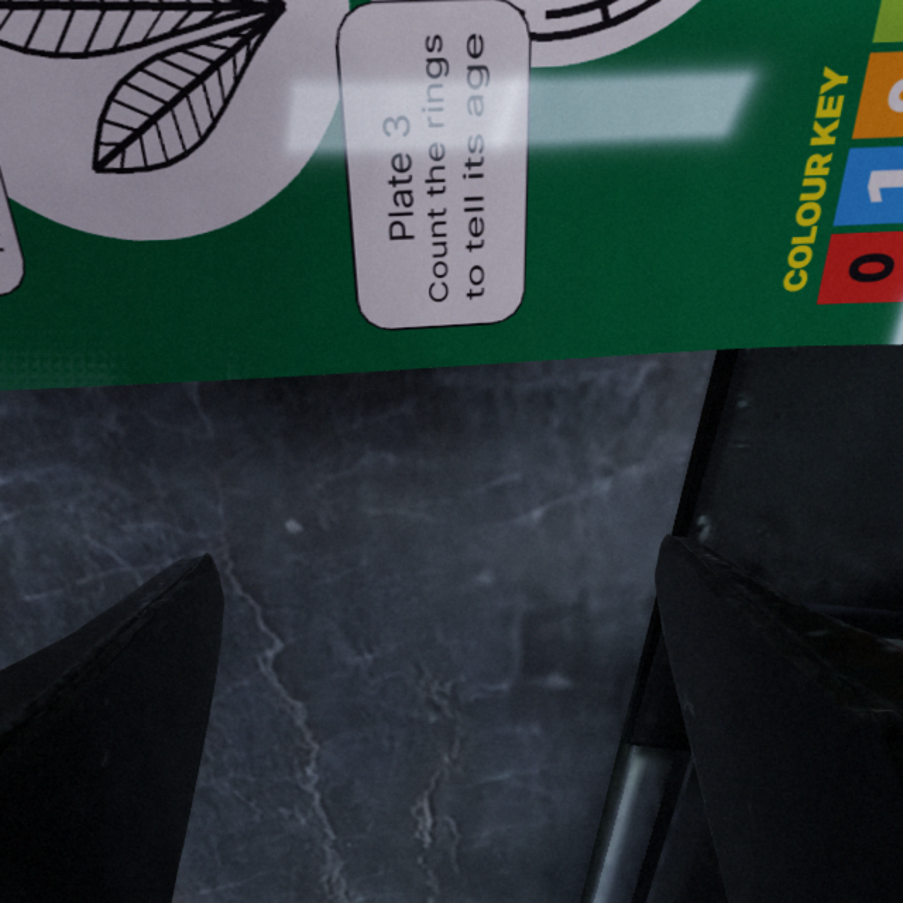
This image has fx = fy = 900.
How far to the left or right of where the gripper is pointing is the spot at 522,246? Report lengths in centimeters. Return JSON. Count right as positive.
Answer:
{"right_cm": 1.2}
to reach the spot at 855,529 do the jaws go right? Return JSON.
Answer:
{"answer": true}
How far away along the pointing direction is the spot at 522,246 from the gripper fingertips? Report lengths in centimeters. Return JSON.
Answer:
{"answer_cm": 0.8}
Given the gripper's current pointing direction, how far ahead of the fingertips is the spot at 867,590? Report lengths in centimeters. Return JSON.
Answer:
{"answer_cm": 1.5}
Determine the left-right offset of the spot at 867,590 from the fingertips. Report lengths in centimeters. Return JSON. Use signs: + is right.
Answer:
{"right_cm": 9.1}
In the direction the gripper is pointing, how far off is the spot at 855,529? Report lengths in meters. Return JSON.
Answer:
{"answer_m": 0.021}
